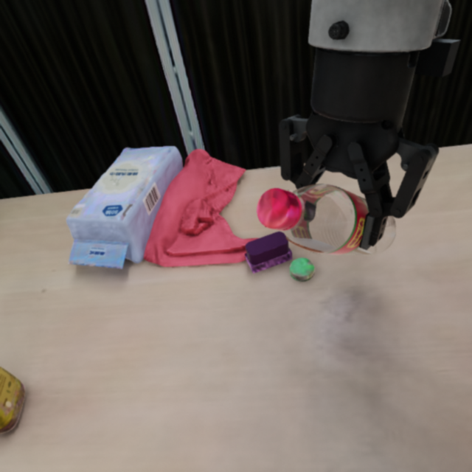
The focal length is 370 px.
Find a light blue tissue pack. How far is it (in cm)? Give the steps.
Position in the image: (119, 235)
Edges: (89, 191), (154, 219)
Apparent size = √((154 - 89)² + (219 - 191)²) = 71 px
Real size ≈ 11.7 cm
Depth = focal length × real size / apparent size = 370 × 11.7 / 71 = 61.0 cm
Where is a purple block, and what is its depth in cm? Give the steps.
Position in the image: (257, 259)
Edges: (246, 259), (288, 244)
Apparent size = √((288 - 246)² + (259 - 244)²) = 45 px
Real size ≈ 6.6 cm
Depth = focal length × real size / apparent size = 370 × 6.6 / 45 = 54.3 cm
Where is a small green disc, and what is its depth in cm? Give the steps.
Position in the image: (296, 272)
Edges: (289, 271), (314, 268)
Apparent size = √((314 - 289)² + (271 - 268)²) = 25 px
Real size ≈ 3.4 cm
Depth = focal length × real size / apparent size = 370 × 3.4 / 25 = 50.3 cm
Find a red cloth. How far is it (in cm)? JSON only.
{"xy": [192, 238], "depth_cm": 59.7}
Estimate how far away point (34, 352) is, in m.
0.50
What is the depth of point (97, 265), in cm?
55.1
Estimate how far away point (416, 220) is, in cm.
56.6
